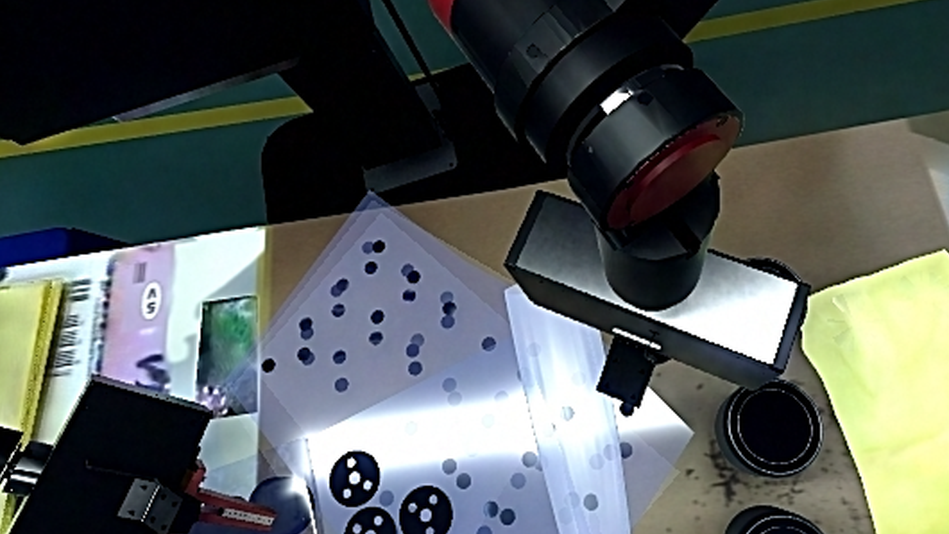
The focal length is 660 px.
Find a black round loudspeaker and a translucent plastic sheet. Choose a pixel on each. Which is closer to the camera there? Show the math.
Black round loudspeaker: pixel (765, 441), depth ≈ 47.2 cm
Translucent plastic sheet: pixel (410, 285), depth ≈ 63.6 cm
Comparison: 47.2 < 63.6
Closer: black round loudspeaker
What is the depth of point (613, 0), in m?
0.17
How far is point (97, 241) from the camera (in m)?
1.12
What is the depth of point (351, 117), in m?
1.07
